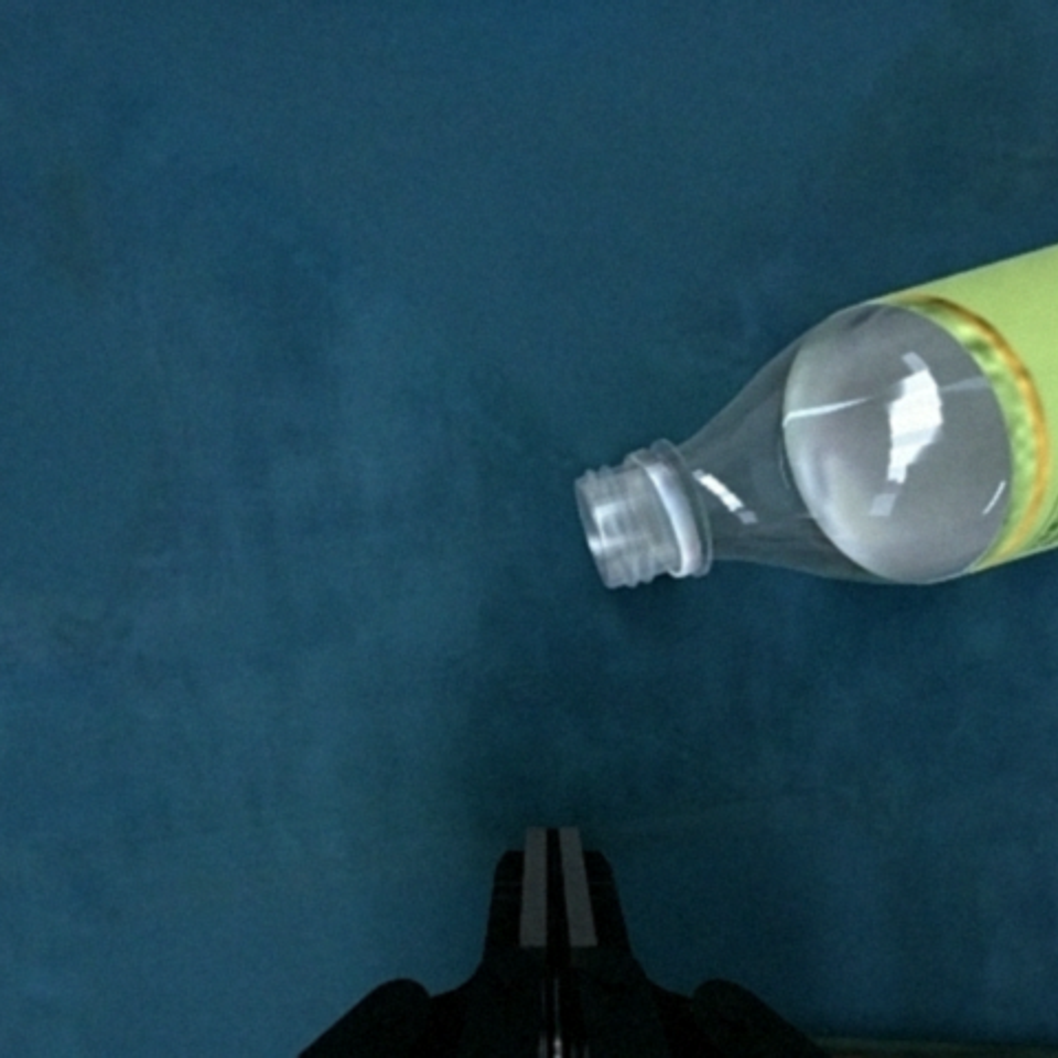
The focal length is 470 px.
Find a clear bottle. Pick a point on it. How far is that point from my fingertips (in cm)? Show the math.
Where the fingertips would meet: at (553, 883), depth ≈ 11.7 cm
Clear bottle: at (865, 466), depth ≈ 7.9 cm
Forward = object depth - fingertip depth = 7.9 - 11.7 = -3.8 cm
Right of the fingertips ≈ 5.2 cm
Down from the fingertips ≈ -9.9 cm
Distance = √(forward² + right² + down²) = √((-3.8)² + 5.2² + (-9.9)²) = 11.8 cm
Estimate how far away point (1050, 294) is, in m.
0.078
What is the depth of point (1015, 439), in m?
0.073
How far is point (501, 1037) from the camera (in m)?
0.070
